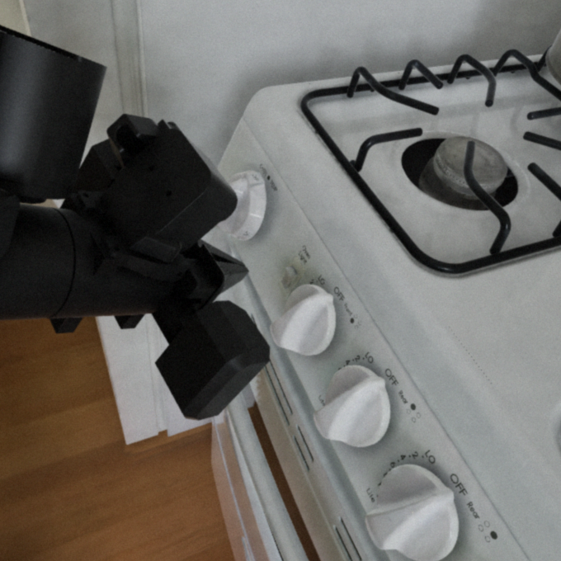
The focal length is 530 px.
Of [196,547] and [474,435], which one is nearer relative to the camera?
[474,435]

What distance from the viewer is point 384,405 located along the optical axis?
319 millimetres

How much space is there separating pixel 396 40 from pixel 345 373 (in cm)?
44.0

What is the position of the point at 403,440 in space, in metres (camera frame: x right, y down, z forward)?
(0.075, 0.097, 0.322)

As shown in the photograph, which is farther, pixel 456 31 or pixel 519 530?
pixel 456 31

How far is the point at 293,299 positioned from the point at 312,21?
12.86 inches

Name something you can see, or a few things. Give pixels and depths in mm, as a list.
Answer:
- stove knob (406, 517): 280 mm
- burner grate (541, 246): 371 mm

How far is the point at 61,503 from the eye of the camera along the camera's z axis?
43.02 inches

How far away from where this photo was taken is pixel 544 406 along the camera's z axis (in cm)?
28.6

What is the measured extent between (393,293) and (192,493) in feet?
3.122

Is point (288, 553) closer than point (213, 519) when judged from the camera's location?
Yes

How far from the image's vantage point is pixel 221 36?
518 millimetres

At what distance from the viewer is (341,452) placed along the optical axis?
364 millimetres

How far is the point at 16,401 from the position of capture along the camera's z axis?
1.226 metres

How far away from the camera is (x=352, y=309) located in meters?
0.360

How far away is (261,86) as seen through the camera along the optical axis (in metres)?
0.582

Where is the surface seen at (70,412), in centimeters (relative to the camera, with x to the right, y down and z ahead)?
(-49.0, 30.9, 122.1)

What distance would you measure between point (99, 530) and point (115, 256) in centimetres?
100.5
